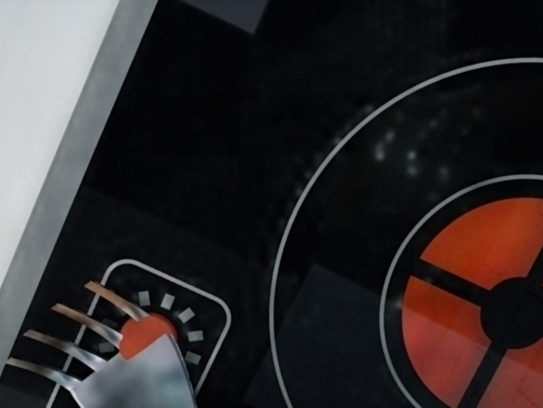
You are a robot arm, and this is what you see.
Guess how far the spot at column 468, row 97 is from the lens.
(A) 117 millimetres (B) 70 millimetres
(A)
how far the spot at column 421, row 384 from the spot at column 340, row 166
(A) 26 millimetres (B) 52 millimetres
(B)
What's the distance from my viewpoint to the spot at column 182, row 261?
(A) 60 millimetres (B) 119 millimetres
(B)
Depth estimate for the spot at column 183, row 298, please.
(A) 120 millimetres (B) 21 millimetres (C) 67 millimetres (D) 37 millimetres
(A)
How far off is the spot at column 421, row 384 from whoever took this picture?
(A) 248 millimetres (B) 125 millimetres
(B)
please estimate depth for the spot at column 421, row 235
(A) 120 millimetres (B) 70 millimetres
(A)
